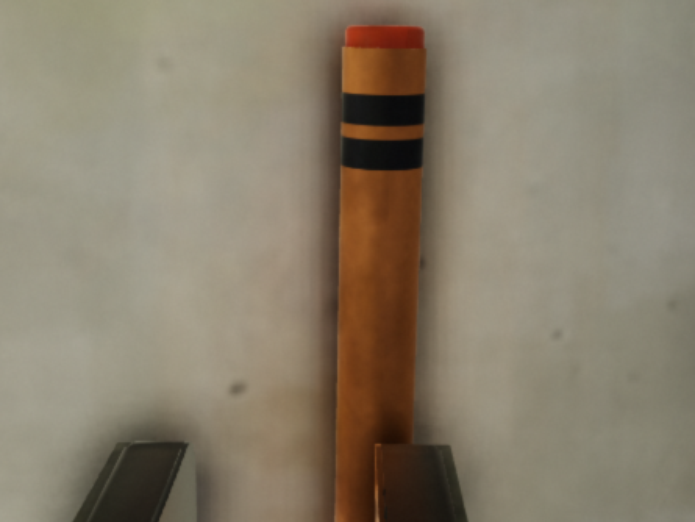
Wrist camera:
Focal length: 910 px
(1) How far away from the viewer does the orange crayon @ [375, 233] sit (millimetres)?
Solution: The z-distance from the camera to the orange crayon @ [375, 233] is 84 millimeters.
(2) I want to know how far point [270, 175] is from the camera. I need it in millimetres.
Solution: The estimated depth of point [270, 175] from the camera is 89 millimeters.
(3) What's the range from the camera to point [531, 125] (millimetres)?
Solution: The photo places point [531, 125] at a depth of 93 millimeters.
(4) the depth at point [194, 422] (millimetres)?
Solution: Point [194, 422] sits 94 millimeters from the camera.
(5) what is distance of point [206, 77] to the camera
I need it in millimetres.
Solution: Point [206, 77] appears at a camera distance of 86 millimeters.
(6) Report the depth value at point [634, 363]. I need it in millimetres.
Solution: Point [634, 363] sits 102 millimeters from the camera.
